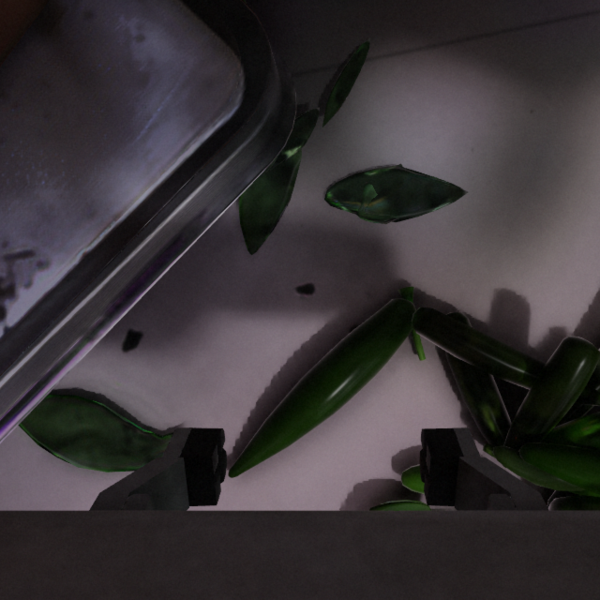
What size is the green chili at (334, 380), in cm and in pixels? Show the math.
Actual size ≈ 12.3 cm
Edges: (231, 478), (414, 305)
Size in pixels = √((414 - 231)² + (478 - 305)²) = 252 px
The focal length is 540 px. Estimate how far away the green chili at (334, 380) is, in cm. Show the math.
Distance = focal length · actual size / size in pixels = 540 · 12.3 / 252 = 26.4 cm
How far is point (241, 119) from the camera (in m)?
0.197
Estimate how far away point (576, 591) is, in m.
0.104
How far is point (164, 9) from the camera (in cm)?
20.4
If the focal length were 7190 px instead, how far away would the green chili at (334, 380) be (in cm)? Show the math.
Distance = focal length · actual size / size in pixels = 7190 · 12.3 / 252 = 350.9 cm
